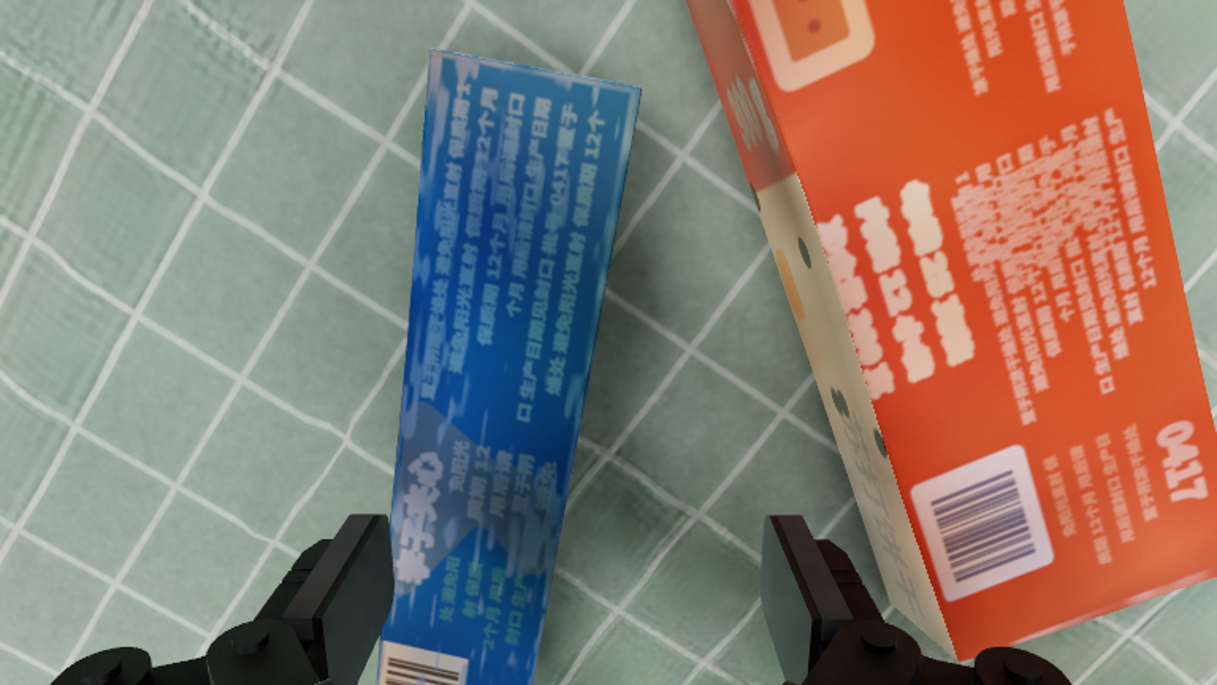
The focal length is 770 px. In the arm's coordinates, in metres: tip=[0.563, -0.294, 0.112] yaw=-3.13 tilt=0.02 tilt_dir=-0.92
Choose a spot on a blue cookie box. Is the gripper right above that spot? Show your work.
Blue cookie box: at (484, 406)
Going straight down, the gripper lands at: (591, 398)
Error right in the picture ≈ -0.026 m
Error up in the picture ≈ 0.015 m
Picture right, in the arm's axes = (cos(yaw), sin(yaw)) = (cos(-3.13), sin(-3.13)) = (-1.000, -0.012)
Picture up, in the arm's axes = (-sin(yaw), cos(yaw)) = (0.012, -1.000)
Move = error right · picture right + error up · picture up = -0.026 · (-1.000, -0.012) + 0.015 · (0.012, -1.000) = (0.026, -0.015) m
Target = tip + move = (0.563, -0.294) + (0.026, -0.015) = (0.589, -0.309) m
Distance to move = √(0.026² + (-0.015)²) = 0.030 m
Lined up (within 0.02 m)? 0.030 ≥ 0.02, so no
